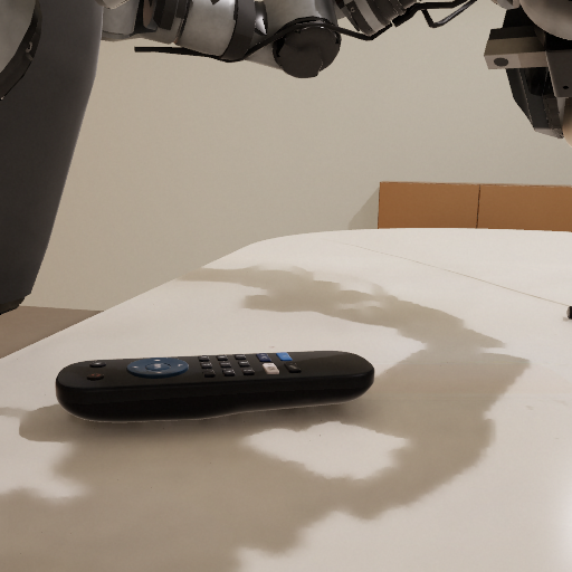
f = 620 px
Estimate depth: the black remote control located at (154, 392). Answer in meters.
0.254
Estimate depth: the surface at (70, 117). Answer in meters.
0.428
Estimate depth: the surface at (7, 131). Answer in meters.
0.368
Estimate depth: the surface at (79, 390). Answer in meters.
0.249
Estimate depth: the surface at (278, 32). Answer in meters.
0.550
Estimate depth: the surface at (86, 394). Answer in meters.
0.249
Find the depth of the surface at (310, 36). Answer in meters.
0.549
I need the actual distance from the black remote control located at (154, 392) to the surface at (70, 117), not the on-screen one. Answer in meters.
0.254
